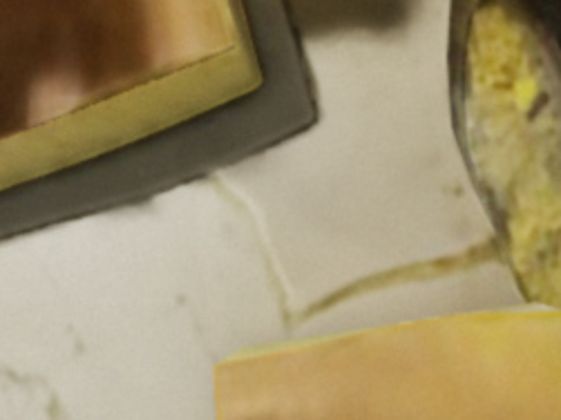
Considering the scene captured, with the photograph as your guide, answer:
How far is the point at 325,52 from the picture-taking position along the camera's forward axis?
0.670ft

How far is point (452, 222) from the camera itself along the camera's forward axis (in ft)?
0.60

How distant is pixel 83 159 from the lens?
215 millimetres

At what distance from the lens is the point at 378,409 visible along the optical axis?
138 millimetres

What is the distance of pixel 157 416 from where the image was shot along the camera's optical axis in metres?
0.19

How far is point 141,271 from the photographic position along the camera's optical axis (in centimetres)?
20.2

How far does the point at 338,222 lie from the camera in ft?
0.62

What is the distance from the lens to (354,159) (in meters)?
0.19

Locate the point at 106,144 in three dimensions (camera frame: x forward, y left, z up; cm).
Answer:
(20.7, 6.8, 2.6)

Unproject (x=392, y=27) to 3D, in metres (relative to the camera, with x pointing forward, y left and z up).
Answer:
(0.200, -0.046, 0.072)

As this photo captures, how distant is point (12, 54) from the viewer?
0.18m

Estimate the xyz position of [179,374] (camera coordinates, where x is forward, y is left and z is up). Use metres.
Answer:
(0.192, 0.037, -0.063)
